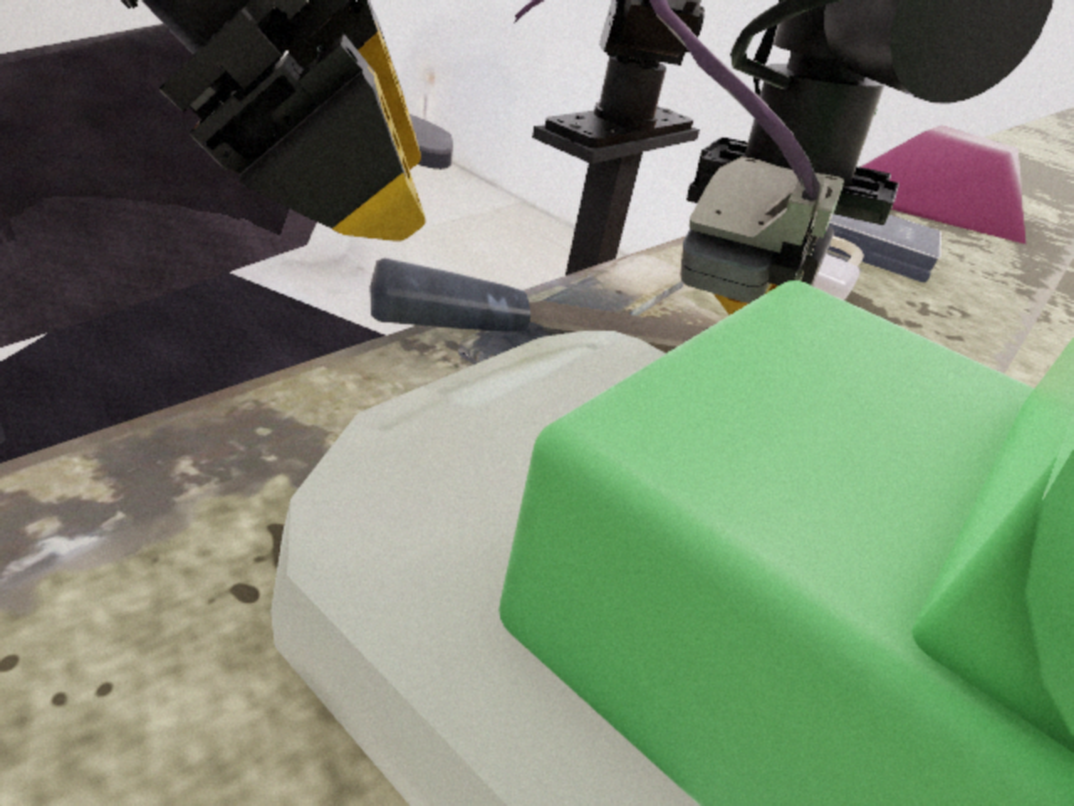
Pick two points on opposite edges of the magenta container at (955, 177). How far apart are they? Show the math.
Physical size ≈ 14.3 cm
Edges: (877, 157), (1021, 194)
Apparent size = √((1021 − 877)² + (194 − 157)²) = 149 px
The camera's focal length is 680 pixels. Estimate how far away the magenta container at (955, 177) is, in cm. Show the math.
Distance from the camera = focal length × physical size ÷ apparent size = 680 × 14.3 ÷ 149 = 65.3 cm
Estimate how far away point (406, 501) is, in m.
0.22
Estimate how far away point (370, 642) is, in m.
0.18
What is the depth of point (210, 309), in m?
1.06
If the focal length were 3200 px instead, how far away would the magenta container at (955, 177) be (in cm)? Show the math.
Distance from the camera = focal length × physical size ÷ apparent size = 3200 × 14.3 ÷ 149 = 307.1 cm
